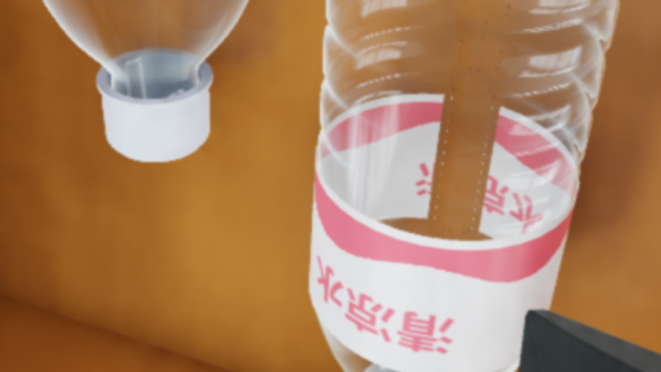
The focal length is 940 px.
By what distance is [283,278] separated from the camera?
0.337 m

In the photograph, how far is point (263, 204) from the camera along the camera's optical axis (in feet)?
1.055

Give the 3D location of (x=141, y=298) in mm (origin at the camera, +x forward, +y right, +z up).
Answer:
(370, -74, -44)

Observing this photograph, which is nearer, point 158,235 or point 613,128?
point 613,128

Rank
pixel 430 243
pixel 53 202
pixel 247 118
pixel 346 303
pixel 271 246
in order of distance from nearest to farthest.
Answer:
pixel 430 243 < pixel 346 303 < pixel 247 118 < pixel 271 246 < pixel 53 202

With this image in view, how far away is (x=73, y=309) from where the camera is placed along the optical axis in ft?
1.275

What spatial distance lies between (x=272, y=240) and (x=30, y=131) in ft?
0.326

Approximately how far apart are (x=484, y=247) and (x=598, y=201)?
6.9cm

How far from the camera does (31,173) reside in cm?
35.3

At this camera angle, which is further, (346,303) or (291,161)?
(291,161)

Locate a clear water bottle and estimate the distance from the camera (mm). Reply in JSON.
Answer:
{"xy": [422, 284], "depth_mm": 230}

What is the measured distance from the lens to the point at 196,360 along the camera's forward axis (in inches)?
14.87

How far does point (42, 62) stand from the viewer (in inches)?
12.61

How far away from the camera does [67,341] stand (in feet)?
1.251

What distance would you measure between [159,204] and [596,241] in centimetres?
14.9

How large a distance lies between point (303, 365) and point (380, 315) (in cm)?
12.5

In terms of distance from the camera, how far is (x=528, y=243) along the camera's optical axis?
227mm

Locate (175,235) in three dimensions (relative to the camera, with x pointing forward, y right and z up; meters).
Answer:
(0.344, -0.057, -0.018)
